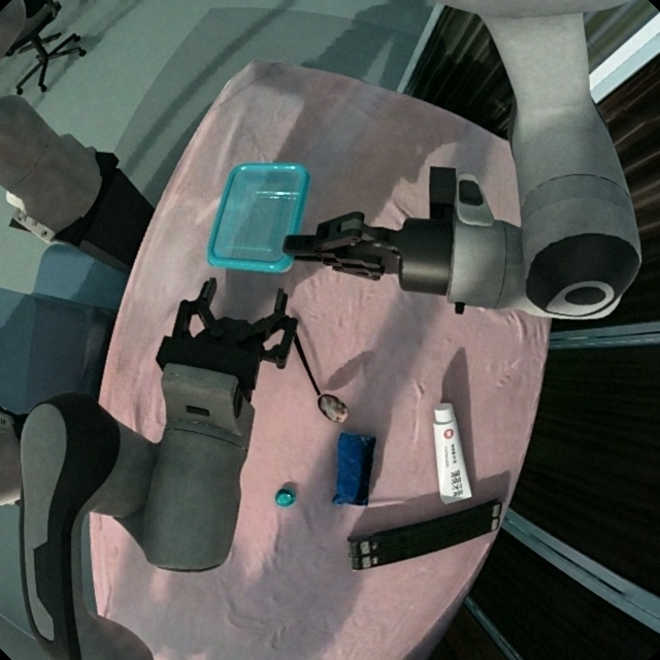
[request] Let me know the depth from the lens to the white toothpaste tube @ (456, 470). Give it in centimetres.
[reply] 42.6
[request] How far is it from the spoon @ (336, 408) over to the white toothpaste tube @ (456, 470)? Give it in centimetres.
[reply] 21.6
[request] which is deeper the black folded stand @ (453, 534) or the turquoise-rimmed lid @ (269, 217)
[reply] black folded stand
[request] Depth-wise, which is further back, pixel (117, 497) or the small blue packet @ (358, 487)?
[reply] small blue packet @ (358, 487)
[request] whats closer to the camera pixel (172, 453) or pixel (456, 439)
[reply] pixel (172, 453)
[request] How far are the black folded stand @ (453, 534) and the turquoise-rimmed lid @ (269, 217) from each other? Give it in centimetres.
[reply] 54.4
